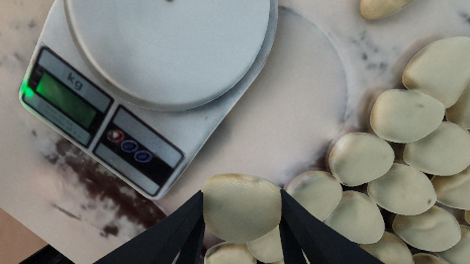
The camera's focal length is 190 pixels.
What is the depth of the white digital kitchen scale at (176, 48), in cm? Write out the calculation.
Physical size ≈ 16.6 cm
Edge pixels: (46, 19), (249, 86)
Apparent size = √((249 − 46)² + (86 − 19)²) = 214 px
Distance = focal length × physical size / apparent size = 190 × 16.6 / 214 = 14.7 cm
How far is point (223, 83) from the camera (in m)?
0.14
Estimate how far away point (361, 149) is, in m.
0.16
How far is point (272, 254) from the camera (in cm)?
17.5
